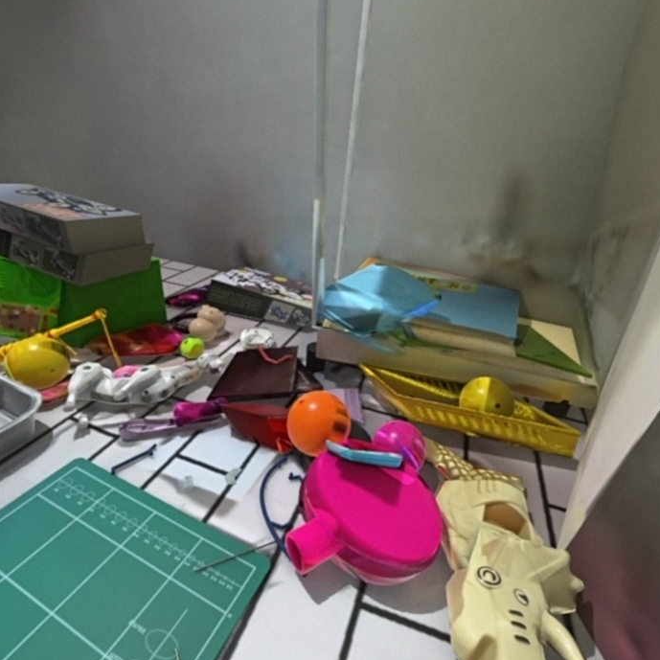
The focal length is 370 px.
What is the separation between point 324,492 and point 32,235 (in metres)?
0.47

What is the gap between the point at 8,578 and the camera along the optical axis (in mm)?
269

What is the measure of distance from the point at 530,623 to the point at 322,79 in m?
0.45

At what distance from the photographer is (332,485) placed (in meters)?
0.31

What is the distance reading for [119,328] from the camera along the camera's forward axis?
570 millimetres

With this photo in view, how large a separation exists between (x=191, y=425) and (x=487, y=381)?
13.00 inches

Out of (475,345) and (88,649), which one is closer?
(88,649)

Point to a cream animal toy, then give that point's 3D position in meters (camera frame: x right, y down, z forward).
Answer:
[498,611], at (0.101, 0.166, 0.223)

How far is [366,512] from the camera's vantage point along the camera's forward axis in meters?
0.29

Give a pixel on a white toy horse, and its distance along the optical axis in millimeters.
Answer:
[145,389], 422 millimeters

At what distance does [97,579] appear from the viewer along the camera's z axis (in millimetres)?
272

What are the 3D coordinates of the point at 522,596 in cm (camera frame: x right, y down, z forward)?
(12.0, 16.5, 23.4)

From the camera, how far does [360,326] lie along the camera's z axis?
456 millimetres

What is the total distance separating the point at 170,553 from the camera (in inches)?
11.45

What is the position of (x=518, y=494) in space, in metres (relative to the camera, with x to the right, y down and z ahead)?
(0.168, 0.145, 0.330)

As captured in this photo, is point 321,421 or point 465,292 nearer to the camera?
point 321,421

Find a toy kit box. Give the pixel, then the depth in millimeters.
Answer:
(112, 235), 479 millimeters

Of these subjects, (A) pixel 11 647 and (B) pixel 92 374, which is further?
(B) pixel 92 374

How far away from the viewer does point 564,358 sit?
484mm

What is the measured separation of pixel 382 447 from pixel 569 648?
171mm
